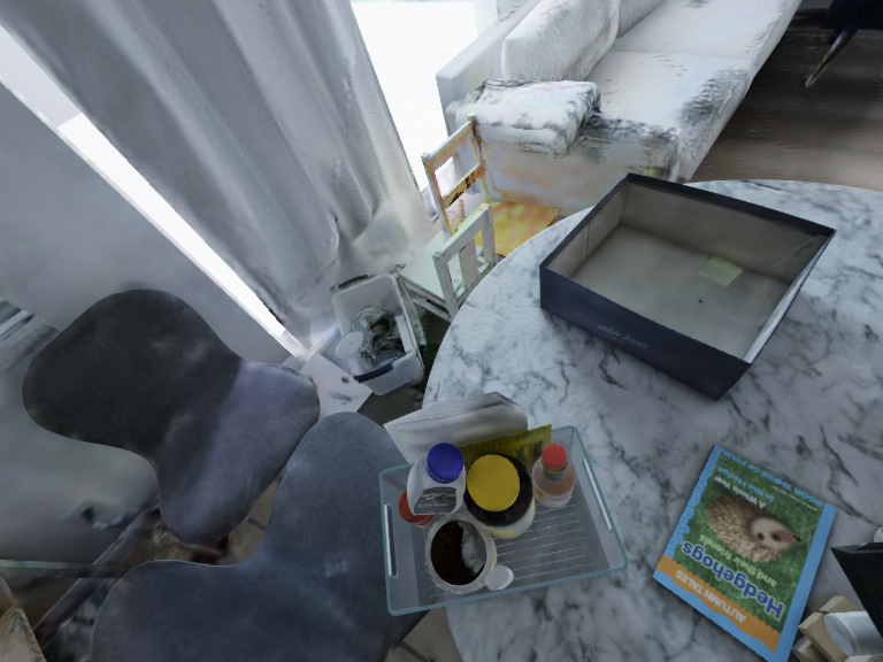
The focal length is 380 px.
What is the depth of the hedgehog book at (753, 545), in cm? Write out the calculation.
True size: about 19.4 cm
Endpoints: (716, 625), (785, 480)
Apparent size = sqrt((785 - 716)^2 + (625 - 480)^2) = 161 px
Depth = focal length * true size / apparent size = 380 * 19.4 / 161 = 45.8 cm
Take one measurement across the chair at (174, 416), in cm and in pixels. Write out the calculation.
True size: about 60.5 cm
Endpoints: (51, 339), (275, 479)
Apparent size = sqrt((275 - 51)^2 + (479 - 339)^2) = 264 px
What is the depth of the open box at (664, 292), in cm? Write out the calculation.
True size: about 30.7 cm
Endpoints: (630, 356), (717, 193)
Apparent size = sqrt((717 - 630)^2 + (356 - 193)^2) = 185 px
Depth = focal length * true size / apparent size = 380 * 30.7 / 185 = 63.1 cm
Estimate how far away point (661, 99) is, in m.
1.562
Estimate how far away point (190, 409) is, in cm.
111.0
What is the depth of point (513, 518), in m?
0.411
